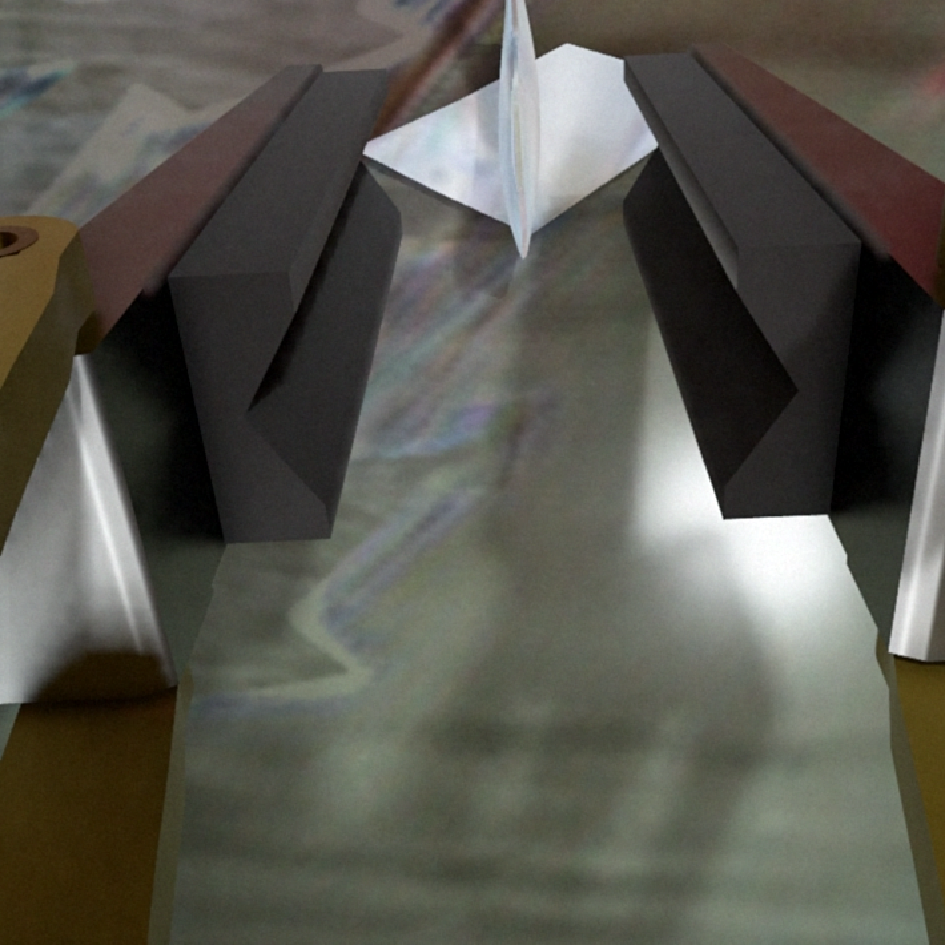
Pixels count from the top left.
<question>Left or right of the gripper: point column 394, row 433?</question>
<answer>left</answer>
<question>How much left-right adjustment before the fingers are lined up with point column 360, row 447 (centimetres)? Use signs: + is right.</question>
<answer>-2.2</answer>
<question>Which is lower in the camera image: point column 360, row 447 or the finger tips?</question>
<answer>point column 360, row 447</answer>
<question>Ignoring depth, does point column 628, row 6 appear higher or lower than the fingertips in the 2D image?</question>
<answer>higher</answer>
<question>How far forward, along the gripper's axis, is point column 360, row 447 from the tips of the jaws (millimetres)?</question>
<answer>6</answer>
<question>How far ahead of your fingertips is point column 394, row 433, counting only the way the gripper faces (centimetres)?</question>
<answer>0.8</answer>
